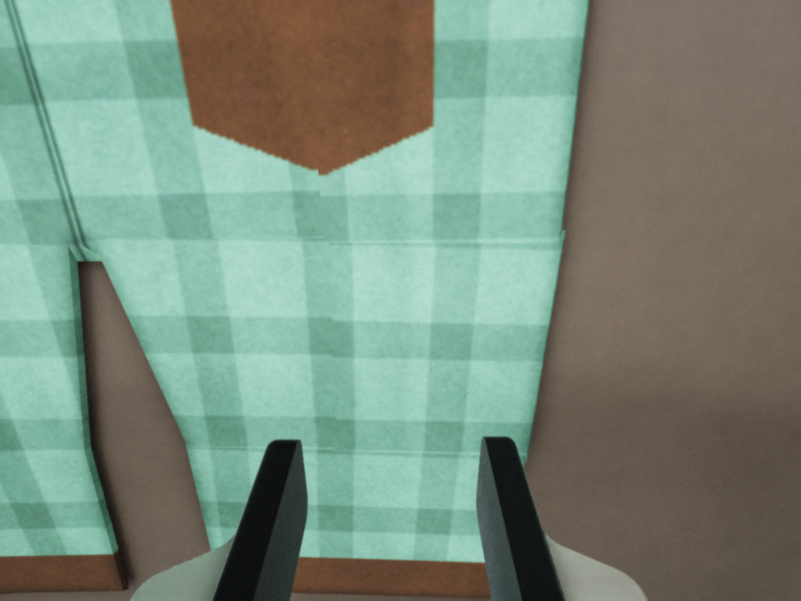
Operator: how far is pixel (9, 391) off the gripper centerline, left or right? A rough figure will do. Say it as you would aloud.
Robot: left by fourteen centimetres
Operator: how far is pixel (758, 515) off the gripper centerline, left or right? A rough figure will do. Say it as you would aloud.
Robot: right by fifteen centimetres
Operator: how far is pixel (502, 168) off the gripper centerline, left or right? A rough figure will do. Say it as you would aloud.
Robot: right by three centimetres
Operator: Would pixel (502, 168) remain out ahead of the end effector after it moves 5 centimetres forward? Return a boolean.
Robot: true
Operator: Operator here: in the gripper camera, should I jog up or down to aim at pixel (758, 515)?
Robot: down
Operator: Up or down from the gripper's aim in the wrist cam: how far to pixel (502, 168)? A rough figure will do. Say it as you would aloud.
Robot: up by five centimetres
